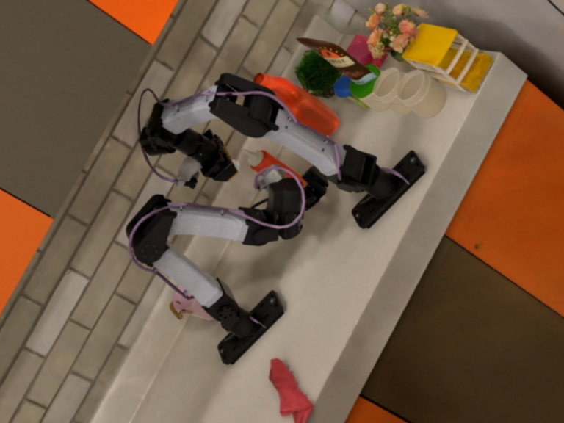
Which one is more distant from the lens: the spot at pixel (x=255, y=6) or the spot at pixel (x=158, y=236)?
the spot at pixel (x=255, y=6)
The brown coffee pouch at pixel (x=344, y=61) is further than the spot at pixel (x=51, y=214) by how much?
approx. 0.39 m
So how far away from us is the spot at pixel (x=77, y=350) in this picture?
approx. 3.06 m
